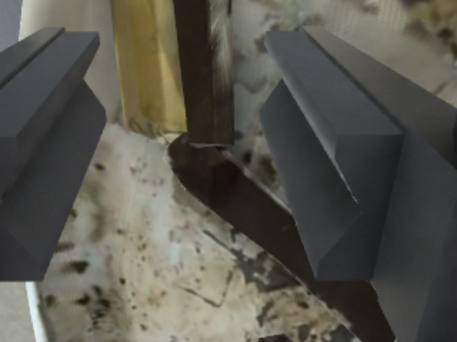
| point x=169, y=136 sideways distance from gripper | 0.4 centimetres to the left |
| fingertips → the yellow brown angular fragment | 1.6 centimetres |
| TCP lateral offset to point x=197, y=161 | 0.4 centimetres to the right |
| point x=169, y=136 offset from the jaw tips along pointing direction | 1.6 centimetres |
| point x=197, y=161 depth along approach from the jaw tips | 1.7 centimetres |
